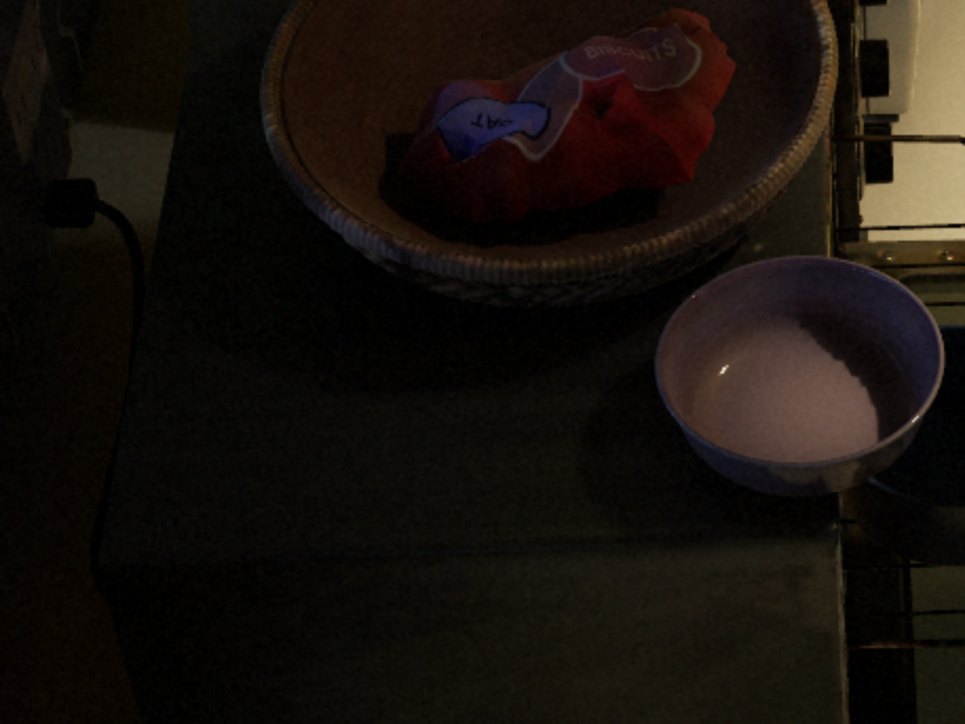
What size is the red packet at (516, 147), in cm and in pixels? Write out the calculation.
Actual size: about 15.4 cm
Edge pixels: (399, 185), (732, 78)
Size in the image = sqrt((732 - 399)^2 + (185 - 78)^2) = 350 px
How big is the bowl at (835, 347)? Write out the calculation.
Actual size: about 11.6 cm
Edge pixels: (655, 375), (943, 375)
Size in the image = 943 - 655 = 288 px
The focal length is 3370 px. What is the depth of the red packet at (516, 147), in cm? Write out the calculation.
Depth = focal length * actual size / size in the image = 3370 * 15.4 / 350 = 148.3 cm
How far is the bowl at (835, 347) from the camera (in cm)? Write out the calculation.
Depth = focal length * actual size / size in the image = 3370 * 11.6 / 288 = 135.7 cm
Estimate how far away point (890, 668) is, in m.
1.525
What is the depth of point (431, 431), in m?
1.389
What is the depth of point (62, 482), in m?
1.710
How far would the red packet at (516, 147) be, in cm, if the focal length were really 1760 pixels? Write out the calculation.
Depth = focal length * actual size / size in the image = 1760 * 15.4 / 350 = 77.4 cm
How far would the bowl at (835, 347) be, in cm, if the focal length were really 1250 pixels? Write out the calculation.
Depth = focal length * actual size / size in the image = 1250 * 11.6 / 288 = 50.3 cm
